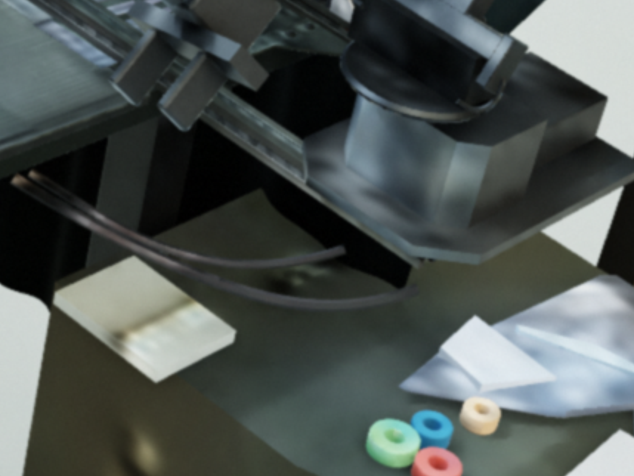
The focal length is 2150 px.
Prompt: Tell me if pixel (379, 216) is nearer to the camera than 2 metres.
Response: Yep

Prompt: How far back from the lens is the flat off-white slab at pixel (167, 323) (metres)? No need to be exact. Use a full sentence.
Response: Judging by eye, the flat off-white slab at pixel (167, 323) is 1.6 metres from the camera.

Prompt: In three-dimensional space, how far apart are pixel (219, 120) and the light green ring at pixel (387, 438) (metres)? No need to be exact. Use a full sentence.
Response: Going straight from pixel (219, 120) to the light green ring at pixel (387, 438) covers 0.3 metres.

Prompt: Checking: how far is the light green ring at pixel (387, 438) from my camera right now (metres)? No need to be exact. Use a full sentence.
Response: The depth of the light green ring at pixel (387, 438) is 1.6 metres.

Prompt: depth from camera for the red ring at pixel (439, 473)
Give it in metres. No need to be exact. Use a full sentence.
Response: Measured from the camera, the red ring at pixel (439, 473) is 1.5 metres away.

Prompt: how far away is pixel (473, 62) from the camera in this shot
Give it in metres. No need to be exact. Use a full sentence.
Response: The distance between the lens and pixel (473, 62) is 1.3 metres.

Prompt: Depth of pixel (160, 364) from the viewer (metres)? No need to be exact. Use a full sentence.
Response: In this image, the depth of pixel (160, 364) is roughly 1.6 metres.

